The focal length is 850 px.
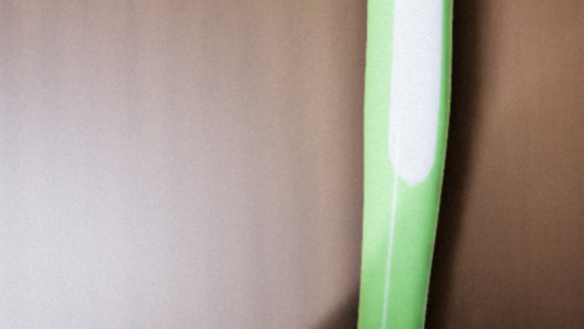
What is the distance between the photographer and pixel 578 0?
0.11m

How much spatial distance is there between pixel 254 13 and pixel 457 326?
0.156ft

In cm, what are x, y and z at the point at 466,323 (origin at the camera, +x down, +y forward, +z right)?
(2.0, 10.7, 2.2)

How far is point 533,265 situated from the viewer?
4.19 inches

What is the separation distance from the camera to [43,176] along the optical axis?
0.362ft

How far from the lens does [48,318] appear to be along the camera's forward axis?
0.362ft

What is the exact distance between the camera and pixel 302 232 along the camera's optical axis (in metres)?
0.11

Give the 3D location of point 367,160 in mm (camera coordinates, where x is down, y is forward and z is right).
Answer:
(-1, 99, 9)

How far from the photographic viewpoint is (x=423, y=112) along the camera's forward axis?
9.5 centimetres

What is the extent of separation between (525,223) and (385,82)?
0.090 ft

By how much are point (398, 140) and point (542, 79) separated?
2.4 centimetres

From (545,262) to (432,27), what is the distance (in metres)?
0.03

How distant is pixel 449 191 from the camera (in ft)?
0.35

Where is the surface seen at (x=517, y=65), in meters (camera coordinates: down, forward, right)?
(-0.013, 0.107, 0.029)

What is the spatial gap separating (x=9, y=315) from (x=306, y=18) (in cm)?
5.4

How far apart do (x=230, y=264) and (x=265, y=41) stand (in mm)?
29

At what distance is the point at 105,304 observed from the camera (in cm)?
11.0

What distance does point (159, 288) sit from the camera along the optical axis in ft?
0.36
